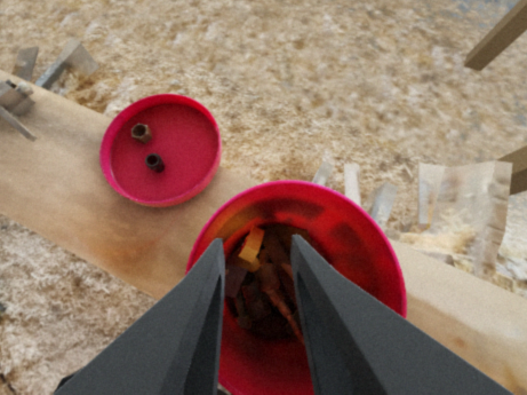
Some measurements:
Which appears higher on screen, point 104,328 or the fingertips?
the fingertips
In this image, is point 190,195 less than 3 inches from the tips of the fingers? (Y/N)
N
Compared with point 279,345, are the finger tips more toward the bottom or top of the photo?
top
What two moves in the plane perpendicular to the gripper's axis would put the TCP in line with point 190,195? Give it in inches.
left 2.2, down 2.0
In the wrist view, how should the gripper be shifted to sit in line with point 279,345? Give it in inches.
right 0.9, down 5.2
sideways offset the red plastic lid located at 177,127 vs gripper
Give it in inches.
left 3.0
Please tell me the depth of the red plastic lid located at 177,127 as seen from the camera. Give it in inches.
10.8
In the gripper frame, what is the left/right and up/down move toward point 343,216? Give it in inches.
right 2.3, down 0.8
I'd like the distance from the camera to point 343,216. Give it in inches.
6.4
